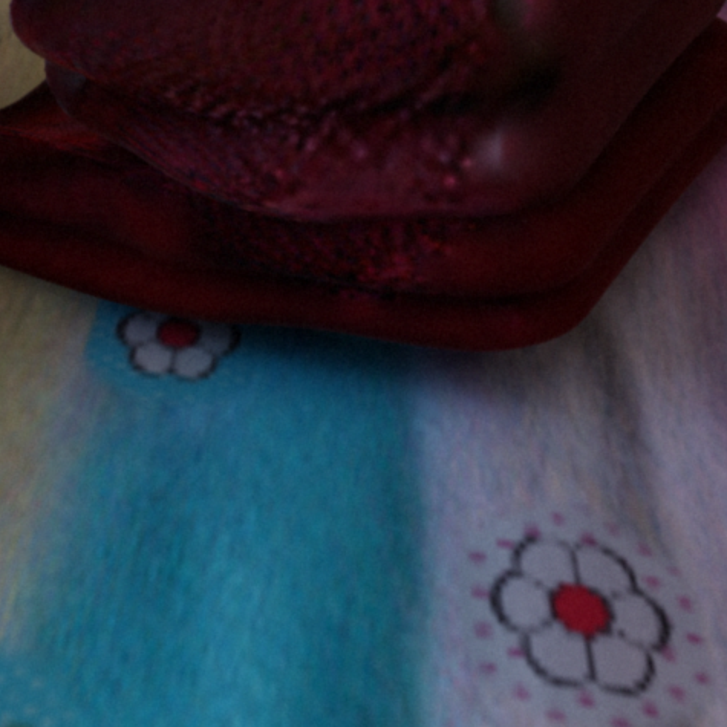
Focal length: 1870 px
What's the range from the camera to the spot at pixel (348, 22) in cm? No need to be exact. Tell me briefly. It's about 52 cm away.
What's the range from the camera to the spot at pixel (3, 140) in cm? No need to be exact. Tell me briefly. It's about 61 cm away.
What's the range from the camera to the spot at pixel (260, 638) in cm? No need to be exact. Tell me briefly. It's about 46 cm away.
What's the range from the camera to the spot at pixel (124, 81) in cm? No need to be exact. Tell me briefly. It's about 54 cm away.
